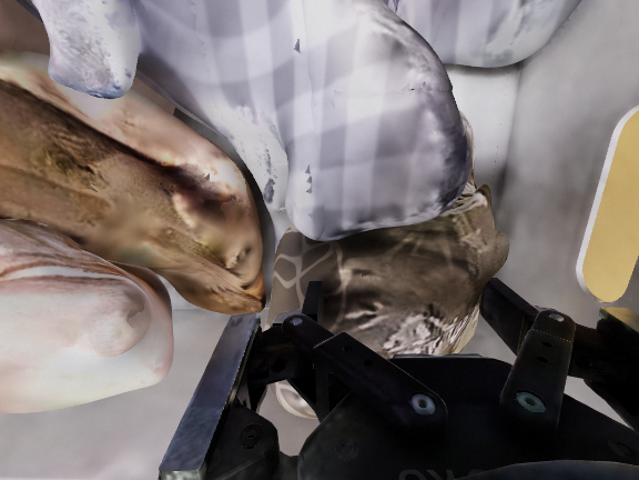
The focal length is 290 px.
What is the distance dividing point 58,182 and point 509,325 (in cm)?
20.7

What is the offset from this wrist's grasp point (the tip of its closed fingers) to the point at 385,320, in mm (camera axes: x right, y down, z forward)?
(-13, 14, -24)

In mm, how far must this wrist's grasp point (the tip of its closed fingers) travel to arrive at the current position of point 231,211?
120

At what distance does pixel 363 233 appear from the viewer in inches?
6.47

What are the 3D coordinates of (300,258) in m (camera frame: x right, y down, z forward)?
(-0.011, 0.012, 0.184)

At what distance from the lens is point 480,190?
0.133 metres

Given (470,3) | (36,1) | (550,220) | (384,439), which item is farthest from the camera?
(550,220)

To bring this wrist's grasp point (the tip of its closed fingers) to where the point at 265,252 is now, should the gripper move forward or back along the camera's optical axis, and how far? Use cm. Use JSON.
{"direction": "forward", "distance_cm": 12.1}

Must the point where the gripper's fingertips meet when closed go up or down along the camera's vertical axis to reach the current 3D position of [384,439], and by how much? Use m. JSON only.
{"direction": "down", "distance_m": 0.020}

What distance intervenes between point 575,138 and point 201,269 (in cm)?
26.2

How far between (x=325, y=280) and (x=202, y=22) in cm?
14.8

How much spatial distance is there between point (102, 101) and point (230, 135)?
0.211 ft

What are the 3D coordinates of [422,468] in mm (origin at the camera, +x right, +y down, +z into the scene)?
(22, 49, 60)

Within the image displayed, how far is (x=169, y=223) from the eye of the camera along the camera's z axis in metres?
0.179

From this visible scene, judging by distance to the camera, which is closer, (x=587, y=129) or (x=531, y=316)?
(x=531, y=316)

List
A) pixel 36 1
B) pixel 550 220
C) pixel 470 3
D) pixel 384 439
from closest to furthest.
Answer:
pixel 384 439 < pixel 36 1 < pixel 470 3 < pixel 550 220

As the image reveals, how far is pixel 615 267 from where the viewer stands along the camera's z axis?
25.6 centimetres

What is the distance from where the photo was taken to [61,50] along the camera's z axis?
0.392 ft

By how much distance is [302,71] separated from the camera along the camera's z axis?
0.138 m

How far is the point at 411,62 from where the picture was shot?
0.108 m

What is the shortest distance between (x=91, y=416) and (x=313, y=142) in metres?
0.238

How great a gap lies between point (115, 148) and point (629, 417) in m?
0.246

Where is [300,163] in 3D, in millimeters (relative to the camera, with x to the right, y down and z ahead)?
(-9, -41, 157)

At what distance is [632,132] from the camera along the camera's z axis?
0.710 feet

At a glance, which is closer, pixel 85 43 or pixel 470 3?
pixel 85 43

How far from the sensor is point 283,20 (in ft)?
0.445
